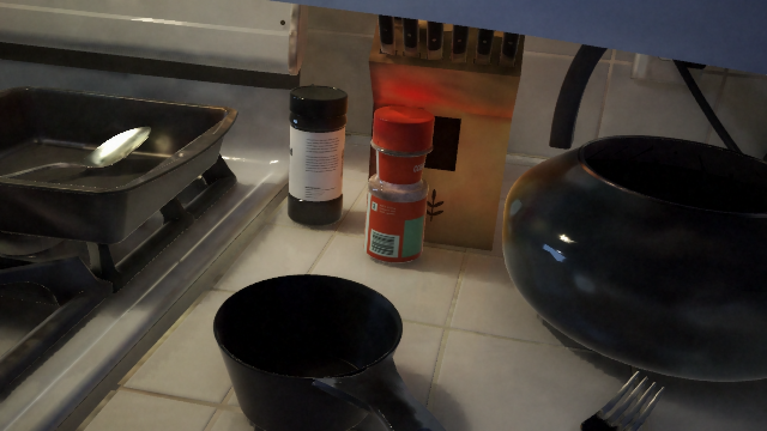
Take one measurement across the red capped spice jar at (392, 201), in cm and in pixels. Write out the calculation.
True span ≈ 4.4 cm
Edge pixels: (366, 200), (426, 204)
Span in the image = √((426 - 366)² + (204 - 200)²) = 60 px
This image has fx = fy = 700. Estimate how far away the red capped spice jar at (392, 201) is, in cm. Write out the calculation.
Depth = focal length × true span / span in the image = 700 × 4.4 / 60 = 51.3 cm
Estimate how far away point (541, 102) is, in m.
0.750
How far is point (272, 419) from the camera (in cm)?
34.2
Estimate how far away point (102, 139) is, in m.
0.638
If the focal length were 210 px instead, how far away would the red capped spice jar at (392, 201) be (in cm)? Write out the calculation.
Depth = focal length × true span / span in the image = 210 × 4.4 / 60 = 15.4 cm
